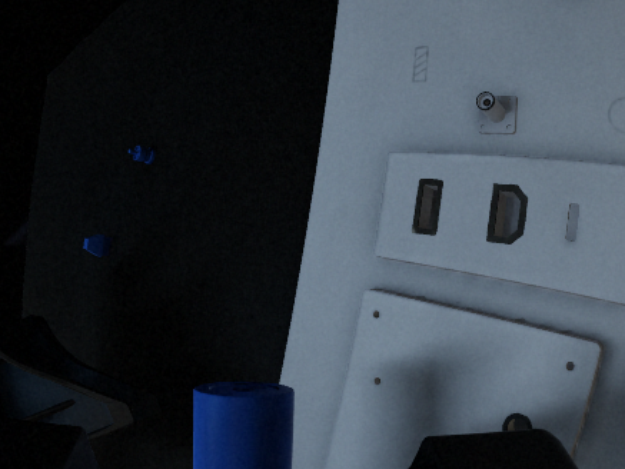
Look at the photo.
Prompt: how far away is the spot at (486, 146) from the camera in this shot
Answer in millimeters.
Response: 201

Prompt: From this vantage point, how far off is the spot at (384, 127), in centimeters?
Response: 23.8

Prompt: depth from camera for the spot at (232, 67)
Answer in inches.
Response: 13.3

